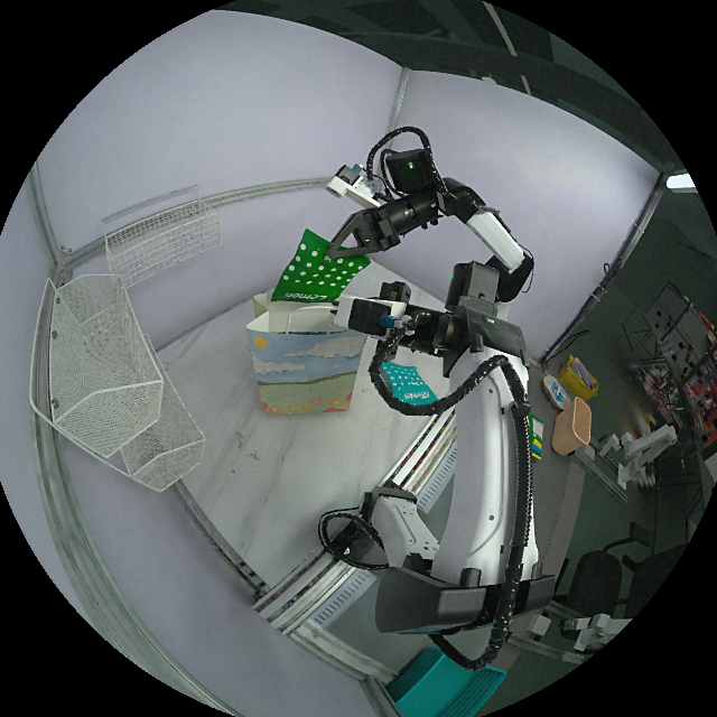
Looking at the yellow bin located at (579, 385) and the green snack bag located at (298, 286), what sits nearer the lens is the green snack bag.
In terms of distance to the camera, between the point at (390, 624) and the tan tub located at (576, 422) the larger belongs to the tan tub located at (576, 422).
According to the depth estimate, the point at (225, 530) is 402 millimeters from the camera.
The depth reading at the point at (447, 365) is 241 millimeters.
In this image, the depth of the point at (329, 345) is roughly 447 millimeters.
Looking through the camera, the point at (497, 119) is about 533 millimeters away.
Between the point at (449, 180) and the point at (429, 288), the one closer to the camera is the point at (449, 180).
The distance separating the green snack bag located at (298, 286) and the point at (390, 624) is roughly 456 millimeters.
